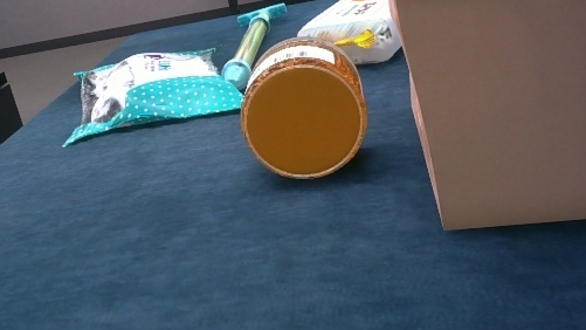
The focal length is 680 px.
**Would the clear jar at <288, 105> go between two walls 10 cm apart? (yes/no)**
Yes

